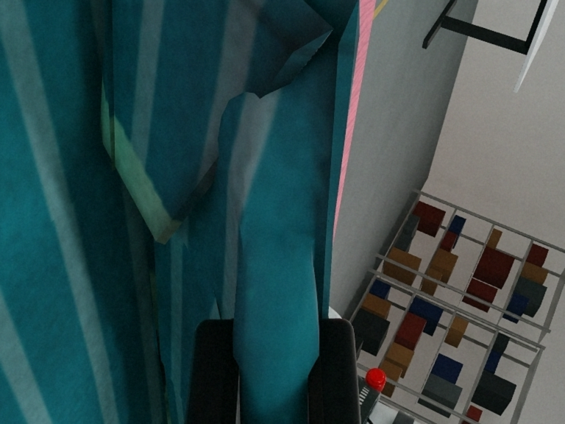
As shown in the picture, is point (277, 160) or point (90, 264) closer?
point (277, 160)

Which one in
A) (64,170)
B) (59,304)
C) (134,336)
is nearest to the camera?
(64,170)

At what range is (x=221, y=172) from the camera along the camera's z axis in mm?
114

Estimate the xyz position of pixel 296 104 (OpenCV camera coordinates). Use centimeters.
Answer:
(0.2, -1.5, 9.5)

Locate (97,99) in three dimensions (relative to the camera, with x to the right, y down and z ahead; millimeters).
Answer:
(-44, -26, 160)

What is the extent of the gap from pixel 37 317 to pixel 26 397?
0.03 m

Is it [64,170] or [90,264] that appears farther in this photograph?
[90,264]

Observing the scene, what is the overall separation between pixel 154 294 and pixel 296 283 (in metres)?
0.12

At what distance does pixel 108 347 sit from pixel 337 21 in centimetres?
16.1

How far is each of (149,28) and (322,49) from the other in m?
0.04

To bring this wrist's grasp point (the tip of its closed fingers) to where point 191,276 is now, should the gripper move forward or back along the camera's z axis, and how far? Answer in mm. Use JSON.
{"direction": "forward", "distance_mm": 54}

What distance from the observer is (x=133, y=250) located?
0.678ft

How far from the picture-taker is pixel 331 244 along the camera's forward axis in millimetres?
99

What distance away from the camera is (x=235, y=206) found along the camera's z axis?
102 millimetres

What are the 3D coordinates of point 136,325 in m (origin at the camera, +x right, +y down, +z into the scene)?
(-0.050, 0.039, 0.231)

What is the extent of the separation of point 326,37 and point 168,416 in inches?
8.11

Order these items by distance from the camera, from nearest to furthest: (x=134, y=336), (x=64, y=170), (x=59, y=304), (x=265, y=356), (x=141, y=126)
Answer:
(x=265, y=356) < (x=141, y=126) < (x=64, y=170) < (x=59, y=304) < (x=134, y=336)

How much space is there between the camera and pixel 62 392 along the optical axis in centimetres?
20.2

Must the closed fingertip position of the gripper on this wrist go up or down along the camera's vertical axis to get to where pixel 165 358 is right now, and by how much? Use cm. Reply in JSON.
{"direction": "down", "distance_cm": 2.4}

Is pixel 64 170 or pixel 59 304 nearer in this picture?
pixel 64 170

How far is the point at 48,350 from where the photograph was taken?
7.29 inches

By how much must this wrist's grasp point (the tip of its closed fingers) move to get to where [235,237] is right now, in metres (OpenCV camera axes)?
(-0.006, -0.019, -0.002)

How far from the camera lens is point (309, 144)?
0.311 feet

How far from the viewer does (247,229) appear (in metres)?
0.10

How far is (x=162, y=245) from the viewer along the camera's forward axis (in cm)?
18.0

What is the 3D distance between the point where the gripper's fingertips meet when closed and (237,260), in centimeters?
1.7
